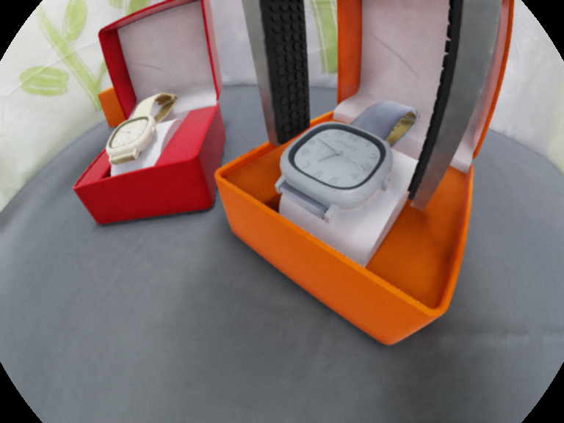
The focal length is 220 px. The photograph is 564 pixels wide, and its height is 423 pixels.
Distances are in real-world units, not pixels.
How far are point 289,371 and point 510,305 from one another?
0.123 metres

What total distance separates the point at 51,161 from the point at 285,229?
1.667 ft

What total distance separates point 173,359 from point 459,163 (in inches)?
6.66

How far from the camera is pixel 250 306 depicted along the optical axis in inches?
3.41

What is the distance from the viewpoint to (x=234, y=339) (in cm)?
7.6

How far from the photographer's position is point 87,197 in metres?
0.105

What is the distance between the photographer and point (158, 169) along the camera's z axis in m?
0.103

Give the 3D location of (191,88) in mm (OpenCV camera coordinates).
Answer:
(-89, -121, 181)

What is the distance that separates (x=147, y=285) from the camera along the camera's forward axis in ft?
0.306

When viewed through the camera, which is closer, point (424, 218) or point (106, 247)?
point (424, 218)

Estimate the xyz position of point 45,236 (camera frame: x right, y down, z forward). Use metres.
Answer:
(-0.220, 0.024, 0.118)

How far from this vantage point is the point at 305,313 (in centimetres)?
8.3

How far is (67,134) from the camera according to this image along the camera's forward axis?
0.288m

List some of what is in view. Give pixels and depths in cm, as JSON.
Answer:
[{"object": "red watch box", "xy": [184, 62], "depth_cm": 16.4}, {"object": "cream wristwatch", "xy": [127, 139], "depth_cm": 10.6}, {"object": "grey wristwatch", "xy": [352, 172], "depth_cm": 6.1}]

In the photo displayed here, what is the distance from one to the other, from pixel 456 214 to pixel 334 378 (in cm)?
8.1

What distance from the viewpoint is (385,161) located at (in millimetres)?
62

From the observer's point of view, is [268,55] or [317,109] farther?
[317,109]

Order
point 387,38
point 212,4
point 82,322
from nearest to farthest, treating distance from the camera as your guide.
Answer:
point 82,322 → point 387,38 → point 212,4
